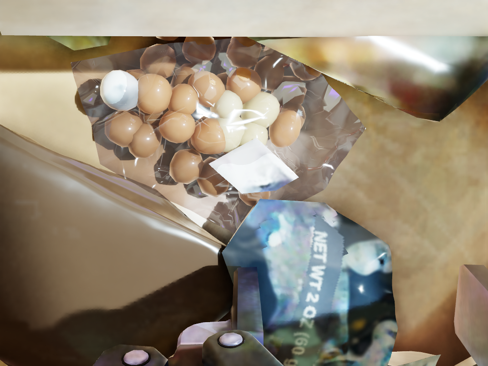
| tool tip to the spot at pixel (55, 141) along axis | 13 millimetres |
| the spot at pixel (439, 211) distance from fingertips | 59 millimetres |
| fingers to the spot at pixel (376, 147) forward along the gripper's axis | 39 millimetres |
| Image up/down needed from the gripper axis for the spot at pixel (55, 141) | Up |
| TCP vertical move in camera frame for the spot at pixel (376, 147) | Up |
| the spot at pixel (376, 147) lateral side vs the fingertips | Right |
